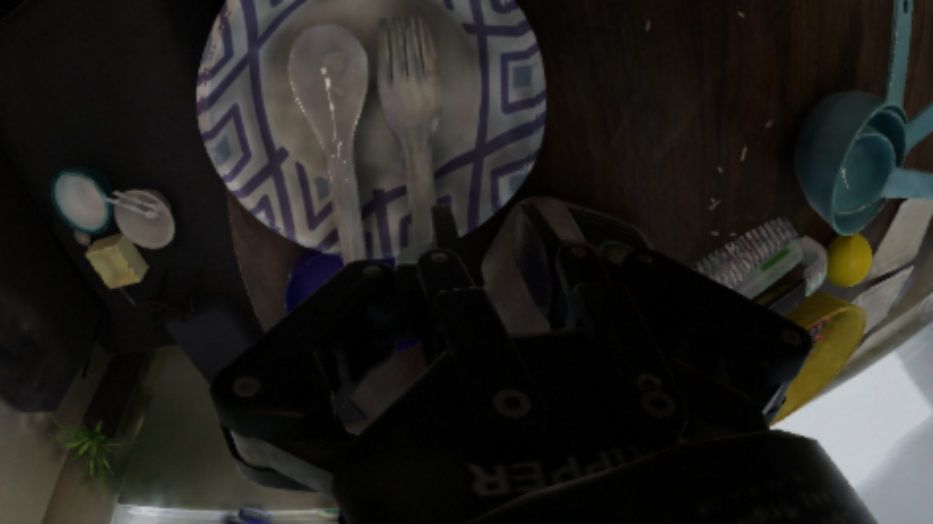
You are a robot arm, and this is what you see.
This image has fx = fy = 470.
### Current distance from fingertips to the big blue measuring utensil at 833,114? A rough figure will do. Tell me briefly.
23 cm, roughly.

### What is the current distance between the fingertips and the white spoon at 313,73? A rough figure will do. Tell me briefly.
My estimate: 10 cm.

### Is the fork at 419,112 inside 3 cm of the manipulator's finger tips? Yes or no?
No.

### how far do my fingers have to go to hit the scrub brush at 757,269, each way
A rough figure will do. Tell me briefly.
That's 22 cm to the right, 7 cm down and 6 cm forward.

### How far are the tips of the gripper jaws from the spot at pixel 820,228? A rough figure will do. Tell me briefly.
It's 33 cm.

